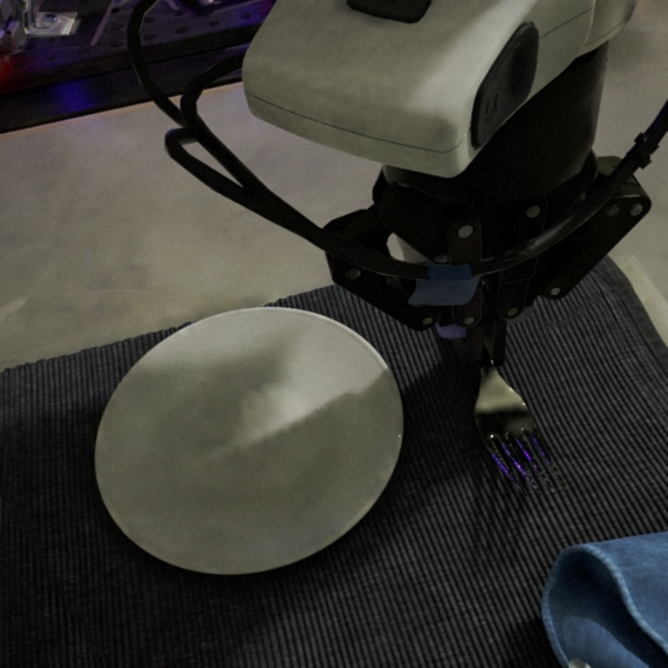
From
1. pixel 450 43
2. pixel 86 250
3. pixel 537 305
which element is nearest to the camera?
pixel 450 43

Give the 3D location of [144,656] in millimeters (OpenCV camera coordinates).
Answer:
(-75, 127, 344)

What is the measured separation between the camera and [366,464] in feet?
1.23

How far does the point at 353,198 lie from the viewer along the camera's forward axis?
1.646 ft

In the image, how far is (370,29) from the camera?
21.5 cm

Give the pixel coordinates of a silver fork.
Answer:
(490,405)

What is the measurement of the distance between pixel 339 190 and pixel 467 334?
16.2 centimetres

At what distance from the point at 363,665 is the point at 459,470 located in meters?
0.09

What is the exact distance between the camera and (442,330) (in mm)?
376

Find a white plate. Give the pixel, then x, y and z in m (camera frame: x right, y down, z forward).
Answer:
[312, 420], at (-0.010, 0.040, 0.399)

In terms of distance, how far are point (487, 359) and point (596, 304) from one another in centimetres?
7.2

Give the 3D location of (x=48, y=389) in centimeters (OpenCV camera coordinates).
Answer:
(-14.3, 2.8, 43.6)

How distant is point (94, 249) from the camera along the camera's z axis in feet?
1.64

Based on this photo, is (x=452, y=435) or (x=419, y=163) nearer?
(x=419, y=163)

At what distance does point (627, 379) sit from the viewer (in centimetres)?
40.0

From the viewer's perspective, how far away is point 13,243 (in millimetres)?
510

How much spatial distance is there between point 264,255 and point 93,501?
16.4 centimetres

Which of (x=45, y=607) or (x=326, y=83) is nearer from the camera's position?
(x=326, y=83)

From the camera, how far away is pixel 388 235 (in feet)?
1.09
